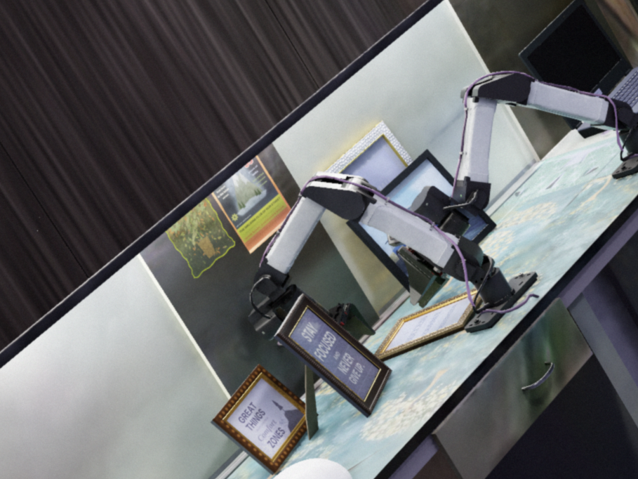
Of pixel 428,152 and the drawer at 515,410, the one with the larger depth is pixel 428,152.
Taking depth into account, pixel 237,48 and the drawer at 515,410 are 0.88 metres apart.
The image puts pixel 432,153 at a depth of 4.58 metres.
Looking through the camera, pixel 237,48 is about 3.71 metres away.
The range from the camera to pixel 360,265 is 4.36 metres.
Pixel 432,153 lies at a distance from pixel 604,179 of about 0.43 metres.
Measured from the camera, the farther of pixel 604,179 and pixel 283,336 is pixel 604,179.
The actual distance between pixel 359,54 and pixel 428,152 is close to 0.62 metres.
